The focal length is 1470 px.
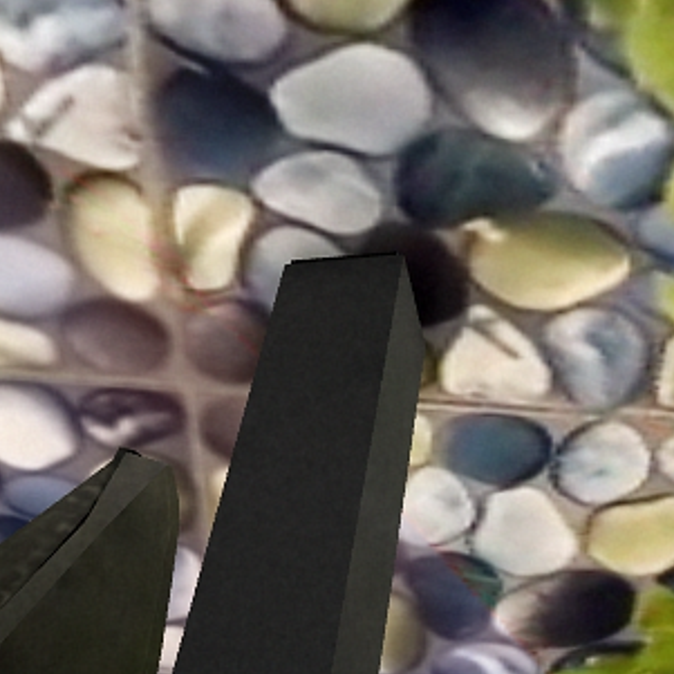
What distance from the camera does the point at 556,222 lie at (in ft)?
1.602

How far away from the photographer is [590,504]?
22.59 inches

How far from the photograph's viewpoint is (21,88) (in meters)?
0.484

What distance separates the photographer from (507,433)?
21.84 inches

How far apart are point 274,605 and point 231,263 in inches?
6.30

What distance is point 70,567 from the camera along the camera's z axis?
10.9 cm

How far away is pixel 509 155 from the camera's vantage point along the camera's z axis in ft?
1.554

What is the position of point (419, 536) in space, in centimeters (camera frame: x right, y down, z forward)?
(3.4, 8.0, 59.9)

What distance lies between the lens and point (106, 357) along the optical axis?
21.93 inches

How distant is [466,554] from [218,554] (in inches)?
8.26

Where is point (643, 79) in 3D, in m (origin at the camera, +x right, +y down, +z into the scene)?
(0.095, -0.080, 0.448)

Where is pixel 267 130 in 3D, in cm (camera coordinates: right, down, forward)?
(-2.3, -6.7, 48.1)

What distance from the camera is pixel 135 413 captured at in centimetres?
57.4

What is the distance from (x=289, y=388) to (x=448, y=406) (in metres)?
0.107

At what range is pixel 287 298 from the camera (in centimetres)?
49.5
